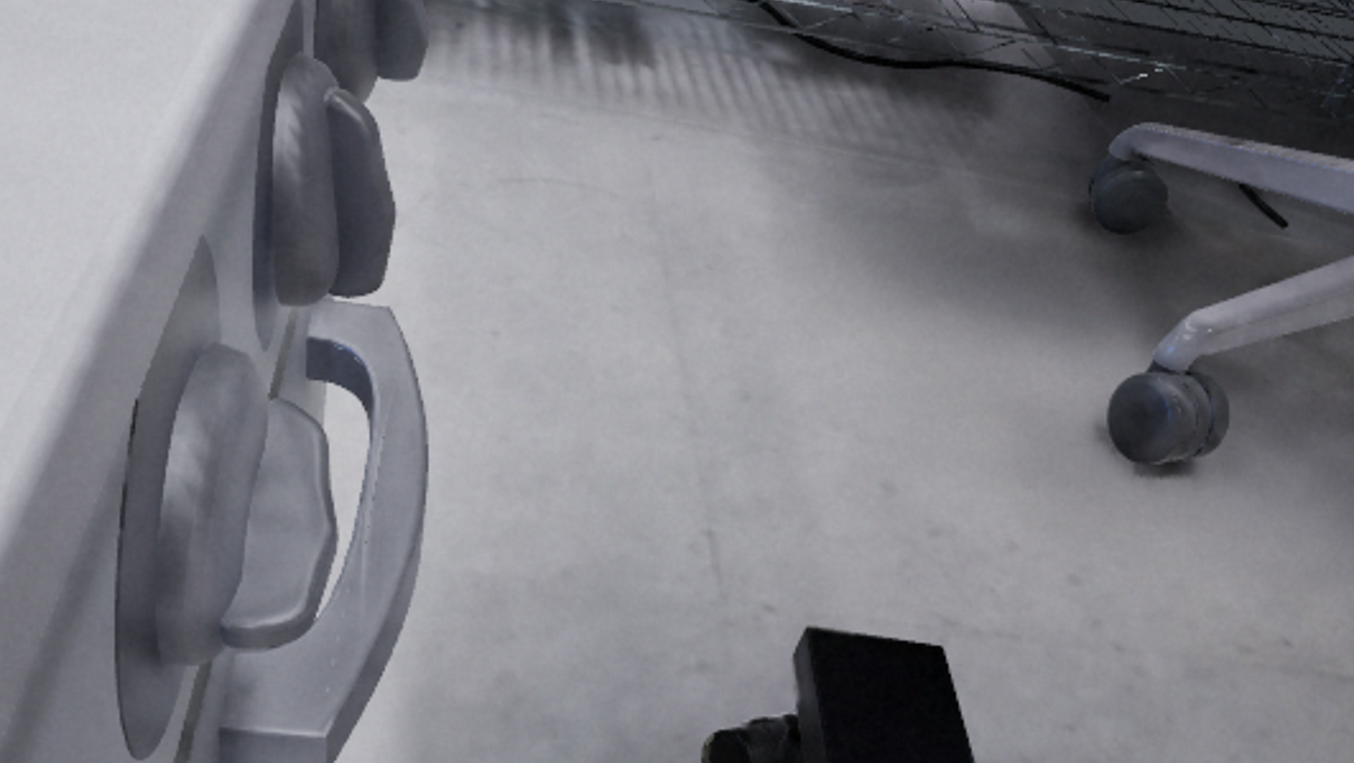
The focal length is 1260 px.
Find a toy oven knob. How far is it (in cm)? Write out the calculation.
Pixel: (355, 200)
Endpoints: (334, 79), (334, 296)
Apparent span = 296 - 79 = 217 px
True span ≈ 3.2 cm
Distance = focal length * true span / apparent span = 1260 * 3.2 / 217 = 18.6 cm
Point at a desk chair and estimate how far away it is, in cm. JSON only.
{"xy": [1138, 412], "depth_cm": 87.6}
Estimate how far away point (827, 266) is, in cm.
103.4
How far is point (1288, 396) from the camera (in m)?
1.014
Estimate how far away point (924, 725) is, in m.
0.554
